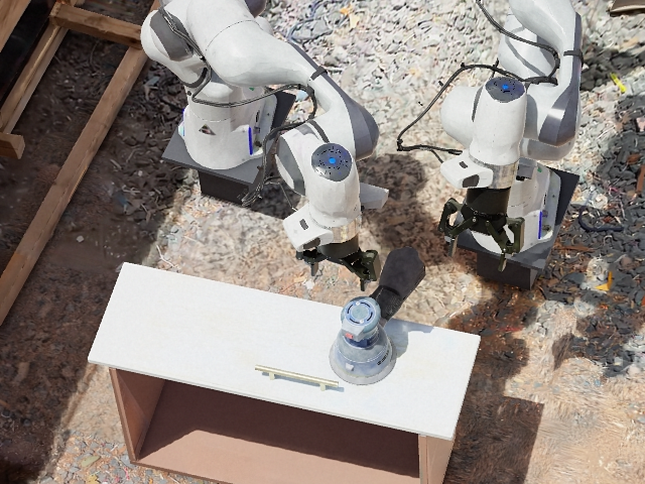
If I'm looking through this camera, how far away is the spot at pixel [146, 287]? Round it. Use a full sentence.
Relative to the camera, the spot at pixel [146, 287] sits at a depth of 16 ft.
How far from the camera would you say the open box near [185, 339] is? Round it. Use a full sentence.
The open box near [185, 339] is at a depth of 15 ft.
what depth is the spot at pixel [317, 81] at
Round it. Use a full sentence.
The distance from the camera to the spot at pixel [317, 81] is 14 ft.
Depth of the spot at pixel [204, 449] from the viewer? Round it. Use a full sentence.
The spot at pixel [204, 449] appears at a camera distance of 16 ft.
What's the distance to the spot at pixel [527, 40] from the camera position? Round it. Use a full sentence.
The spot at pixel [527, 40] is at a depth of 15 ft.
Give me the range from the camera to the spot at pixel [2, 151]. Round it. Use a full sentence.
The image puts the spot at pixel [2, 151] at a depth of 17 ft.
